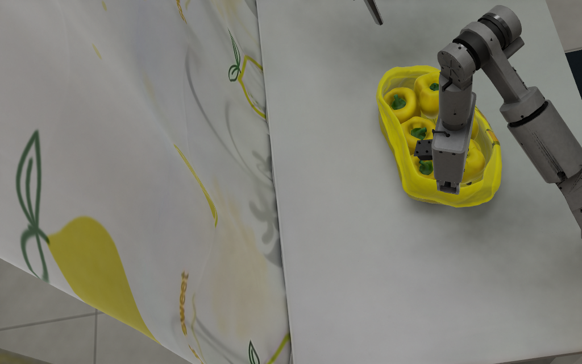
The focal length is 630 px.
### More than 1 metre between the camera and the surface at (521,81)? (yes/no)
no

### The surface at (9,347) or the surface at (279,132): which one is farther away from the camera?
surface at (9,347)

### Not the pixel distance, the real one: how far is the surface at (303,19) from the surface at (279,132) (m)? No need to be exact. Number only.
0.3

### Which has the larger depth value, the surface at (569,136) or the surface at (108,319)?
surface at (108,319)

### Under 0.6 metres from the camera, the surface at (303,19)? (yes/no)
no

### Length of the straight line joining the surface at (521,81) and the surface at (108,319) (m)? No need to be exact. Number only.
1.6

### I want to know how far the surface at (569,136) is from the surface at (9,347). Report lengths in m. No need to be exact. Number only.
1.9

### How far off is the surface at (514,340) from whoever took this picture (m)? No need to be exact. Number only.
1.0

